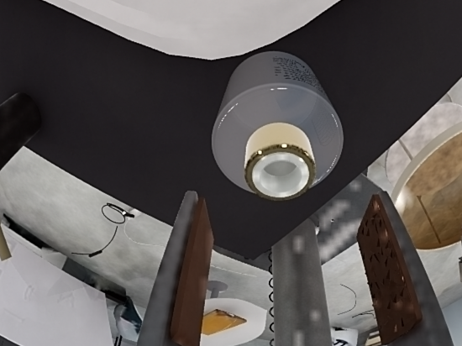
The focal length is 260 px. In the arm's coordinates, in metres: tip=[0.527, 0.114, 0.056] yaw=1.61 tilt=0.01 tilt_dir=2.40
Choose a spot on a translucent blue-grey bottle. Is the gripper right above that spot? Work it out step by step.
Translucent blue-grey bottle: at (277, 96)
Spot straight below the gripper: (282, 165)
Offset right in the image: about -0.003 m
Offset up in the image: about 0.030 m
Image right, in the arm's axes = (cos(yaw), sin(yaw)) = (cos(1.61), sin(1.61)) = (-0.039, 0.999)
Image up, in the arm's axes = (-sin(yaw), cos(yaw)) = (-0.999, -0.039)
Move = offset right * image right + offset up * image up = -0.003 * (-0.039, 0.999) + 0.030 * (-0.999, -0.039) = (-0.030, -0.004) m
Target = tip + move = (0.527, 0.114) + (-0.030, -0.004) = (0.497, 0.110) m
Length of the move = sqrt((-0.030)^2 + (-0.004)^2) = 0.030 m
Lined up (within 0.02 m)? 0.030 >= 0.02, so no
